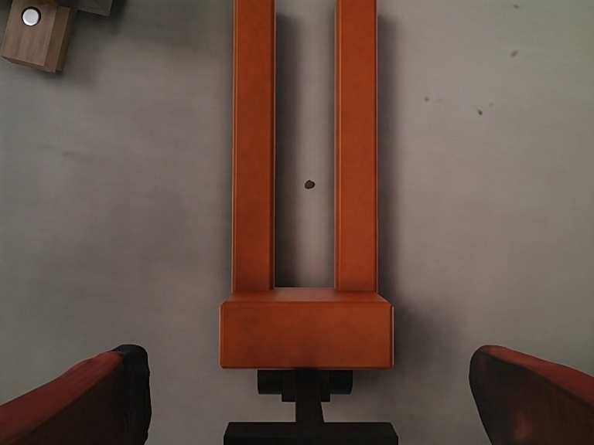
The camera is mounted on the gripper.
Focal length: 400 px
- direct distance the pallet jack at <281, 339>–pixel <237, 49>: 109 mm
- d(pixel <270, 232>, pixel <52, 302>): 95 mm
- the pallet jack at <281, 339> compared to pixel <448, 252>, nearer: The pallet jack at <281, 339>
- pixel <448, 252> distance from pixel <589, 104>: 86 mm
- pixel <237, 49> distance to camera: 155 mm
